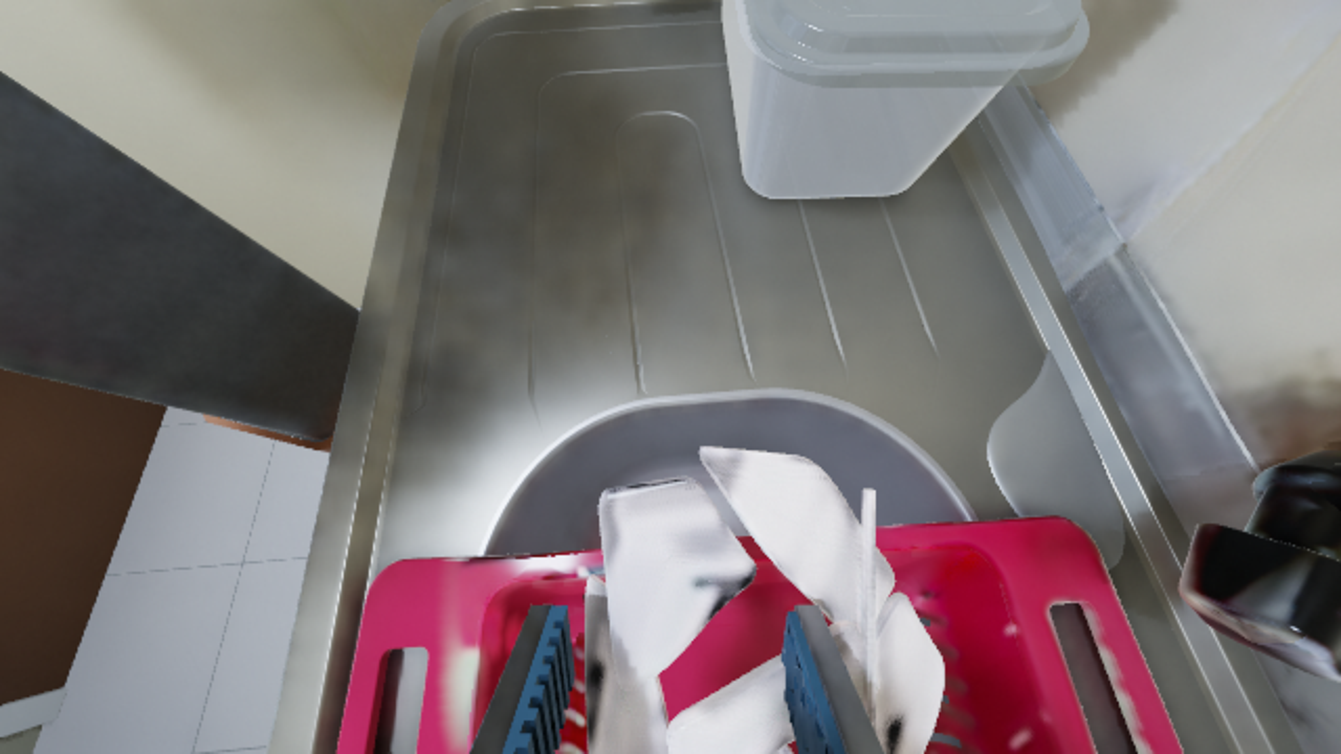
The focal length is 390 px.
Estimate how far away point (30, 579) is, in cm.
99.1
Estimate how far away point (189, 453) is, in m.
1.24
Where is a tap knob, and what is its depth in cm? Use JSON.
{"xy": [1264, 608], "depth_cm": 14.4}
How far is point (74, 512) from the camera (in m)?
1.07
